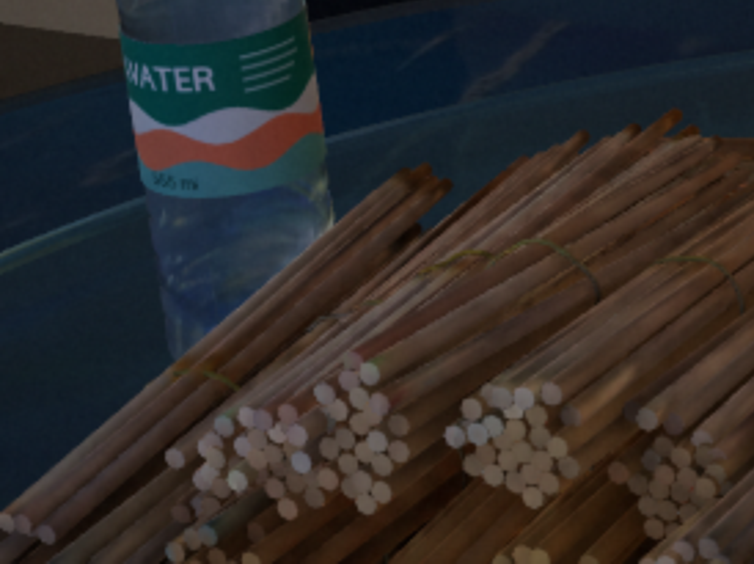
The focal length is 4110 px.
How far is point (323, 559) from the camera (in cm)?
120.6
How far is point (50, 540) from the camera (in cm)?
122.9
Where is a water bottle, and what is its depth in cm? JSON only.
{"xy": [188, 42], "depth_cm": 138.5}
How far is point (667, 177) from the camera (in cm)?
134.2
